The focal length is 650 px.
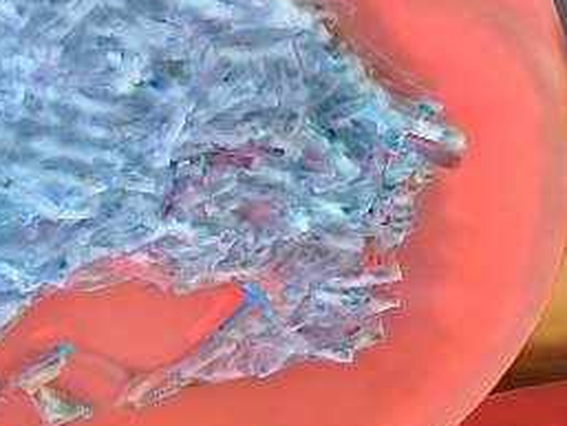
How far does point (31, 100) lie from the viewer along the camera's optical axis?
0.346ft

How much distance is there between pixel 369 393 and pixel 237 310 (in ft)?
0.114

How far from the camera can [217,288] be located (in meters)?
0.154

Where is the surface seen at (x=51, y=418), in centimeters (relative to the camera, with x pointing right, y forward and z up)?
(-6.1, 16.8, -5.4)

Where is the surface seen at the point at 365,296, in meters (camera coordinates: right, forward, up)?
(0.016, 0.150, -0.017)

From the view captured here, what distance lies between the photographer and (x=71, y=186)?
0.114 meters

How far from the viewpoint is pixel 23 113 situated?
10.6 cm

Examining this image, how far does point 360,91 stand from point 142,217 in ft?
0.151

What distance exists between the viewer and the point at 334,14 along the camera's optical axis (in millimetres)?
103

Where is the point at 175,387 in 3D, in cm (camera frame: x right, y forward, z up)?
(-2.8, 17.0, -4.4)

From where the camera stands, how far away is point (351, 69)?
0.110m

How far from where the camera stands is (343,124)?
12.1 cm

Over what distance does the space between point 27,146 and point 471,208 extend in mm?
82

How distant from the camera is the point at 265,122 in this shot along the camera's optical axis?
0.117 m

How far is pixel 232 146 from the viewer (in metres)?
0.121
